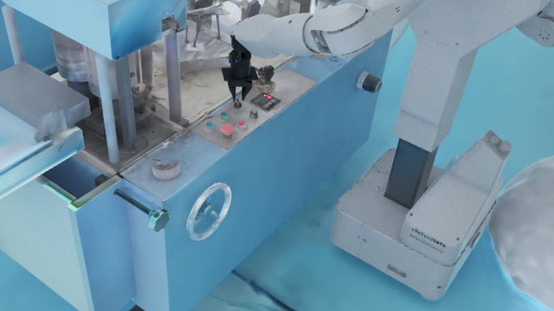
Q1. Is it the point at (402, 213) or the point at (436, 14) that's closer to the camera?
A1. Pretty sure it's the point at (436, 14).

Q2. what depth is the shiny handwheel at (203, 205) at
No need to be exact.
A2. About 1.7 m from the camera.

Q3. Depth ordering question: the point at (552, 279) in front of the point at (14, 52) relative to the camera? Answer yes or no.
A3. no

